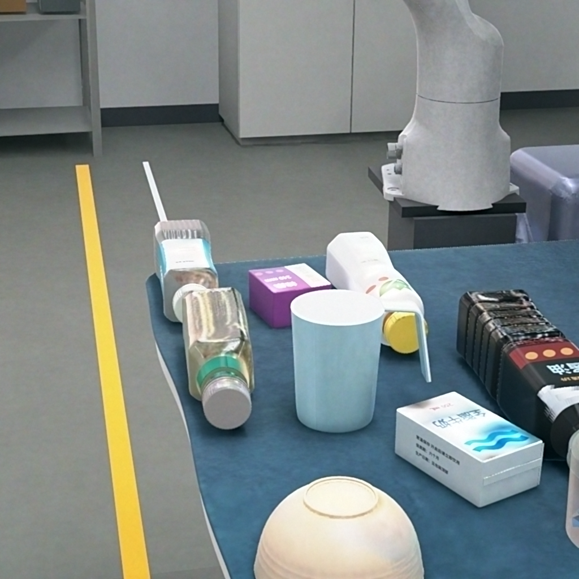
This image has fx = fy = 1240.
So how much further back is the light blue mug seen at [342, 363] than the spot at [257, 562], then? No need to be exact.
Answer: 0.18 metres
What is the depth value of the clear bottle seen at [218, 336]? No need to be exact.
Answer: 1.10 metres
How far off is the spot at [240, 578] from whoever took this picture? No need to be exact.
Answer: 0.85 metres
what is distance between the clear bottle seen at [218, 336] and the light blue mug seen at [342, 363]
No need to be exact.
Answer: 0.13 metres
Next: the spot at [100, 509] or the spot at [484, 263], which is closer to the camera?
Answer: the spot at [484, 263]
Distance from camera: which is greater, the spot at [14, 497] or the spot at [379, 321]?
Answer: the spot at [14, 497]
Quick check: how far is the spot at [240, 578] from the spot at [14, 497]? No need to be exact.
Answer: 1.59 metres
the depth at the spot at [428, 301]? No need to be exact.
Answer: 1.34 metres
